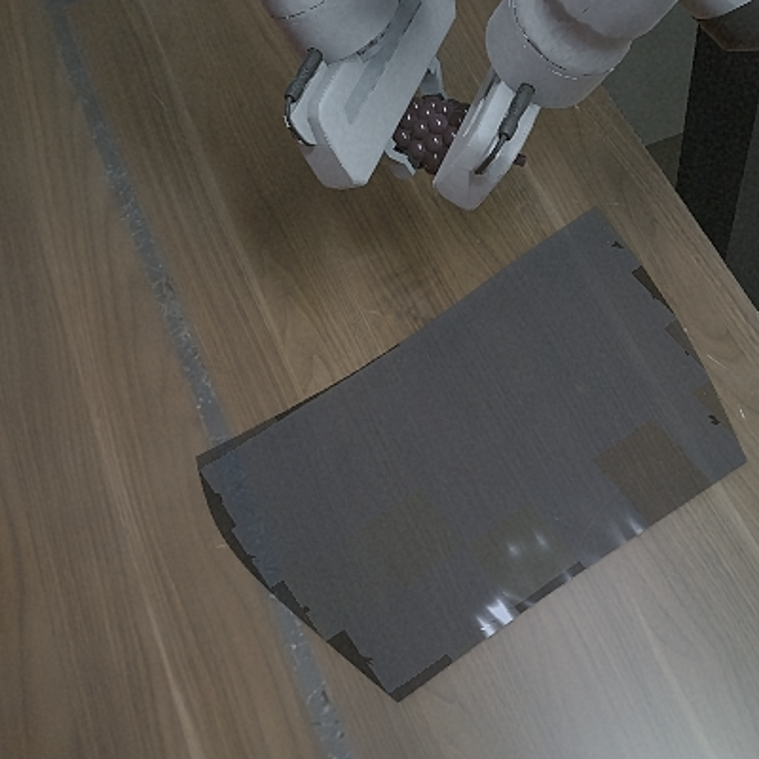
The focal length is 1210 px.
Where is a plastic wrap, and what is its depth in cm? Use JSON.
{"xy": [501, 492], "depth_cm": 97.9}
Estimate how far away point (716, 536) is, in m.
0.94
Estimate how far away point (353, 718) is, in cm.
89.7
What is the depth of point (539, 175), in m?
1.15
